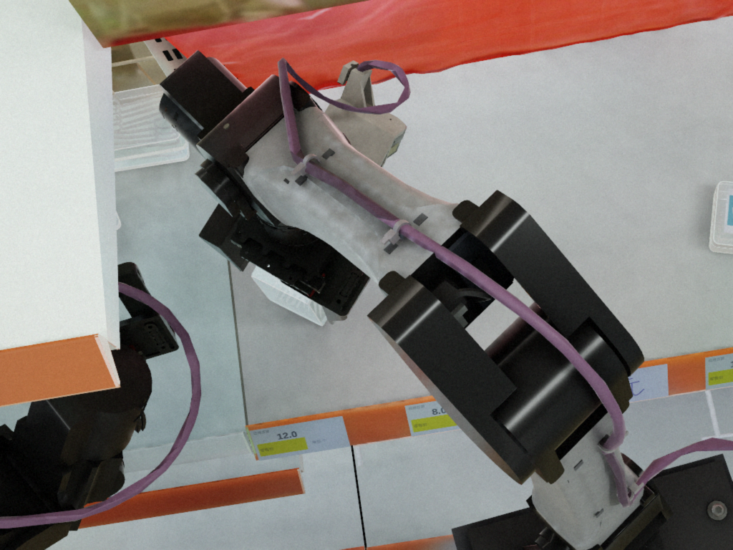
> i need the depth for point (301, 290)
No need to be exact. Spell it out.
Ninety-three centimetres
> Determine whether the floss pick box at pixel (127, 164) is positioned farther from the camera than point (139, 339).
Yep
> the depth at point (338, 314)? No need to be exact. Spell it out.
Ninety-two centimetres
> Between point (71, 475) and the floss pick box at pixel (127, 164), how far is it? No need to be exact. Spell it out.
Thirty-seven centimetres
